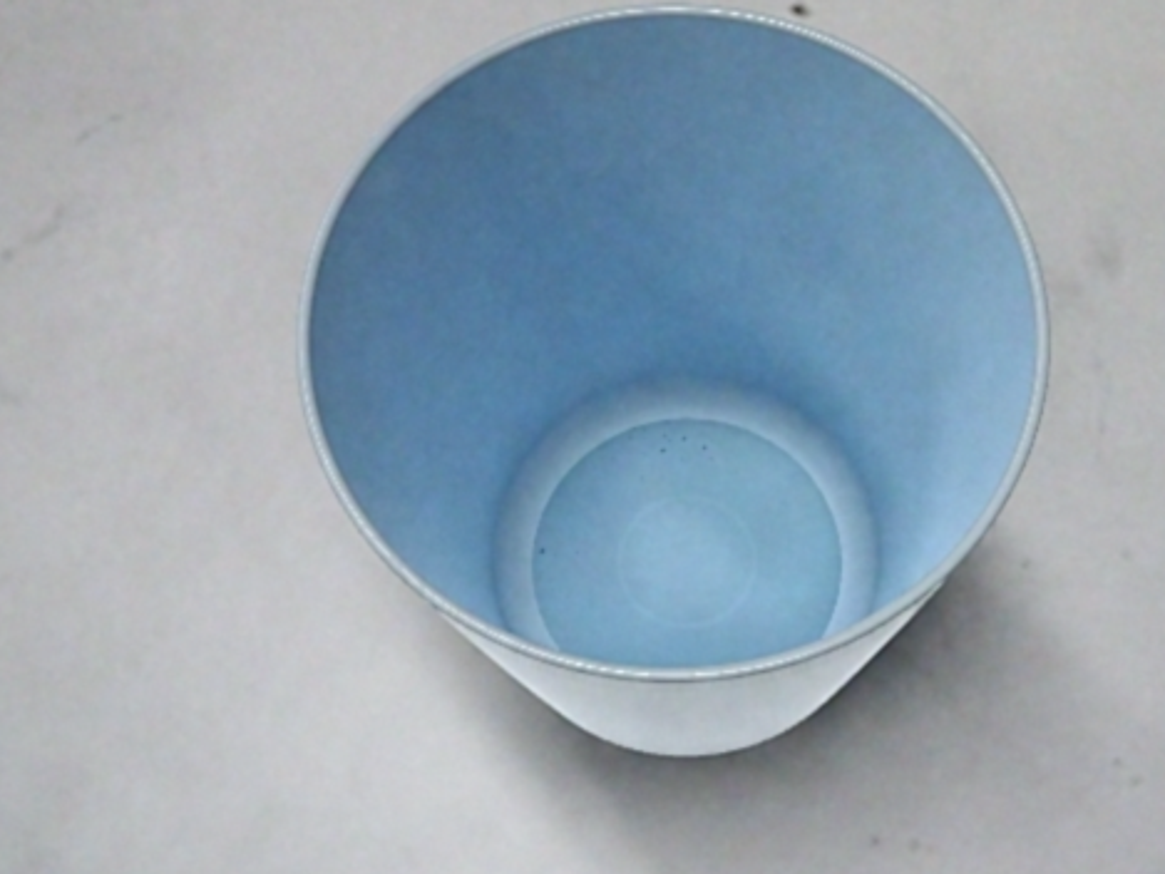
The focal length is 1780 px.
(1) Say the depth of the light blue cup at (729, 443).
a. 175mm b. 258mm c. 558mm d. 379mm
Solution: b
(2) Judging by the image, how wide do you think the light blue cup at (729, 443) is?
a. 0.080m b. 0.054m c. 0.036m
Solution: a
